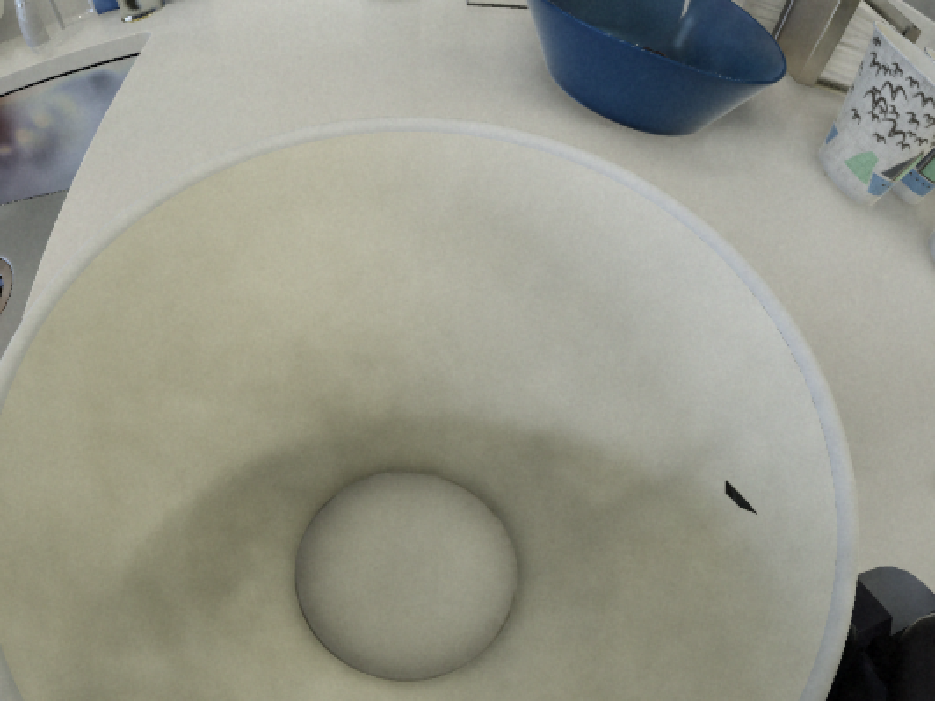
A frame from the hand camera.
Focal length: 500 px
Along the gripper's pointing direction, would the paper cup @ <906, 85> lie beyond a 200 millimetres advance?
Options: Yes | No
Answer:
No
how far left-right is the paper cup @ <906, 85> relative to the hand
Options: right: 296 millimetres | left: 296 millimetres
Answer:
right: 296 millimetres
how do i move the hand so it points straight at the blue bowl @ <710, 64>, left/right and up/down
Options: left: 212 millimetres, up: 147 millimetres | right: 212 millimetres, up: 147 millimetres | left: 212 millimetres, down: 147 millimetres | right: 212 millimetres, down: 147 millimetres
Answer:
right: 212 millimetres, up: 147 millimetres
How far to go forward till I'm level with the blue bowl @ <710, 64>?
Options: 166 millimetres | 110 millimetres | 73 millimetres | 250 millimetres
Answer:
250 millimetres
